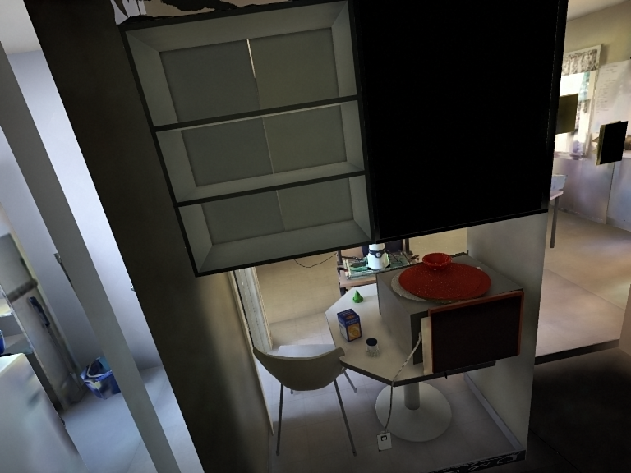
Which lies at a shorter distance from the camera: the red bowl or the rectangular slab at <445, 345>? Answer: The rectangular slab
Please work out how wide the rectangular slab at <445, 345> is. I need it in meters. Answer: 0.46m
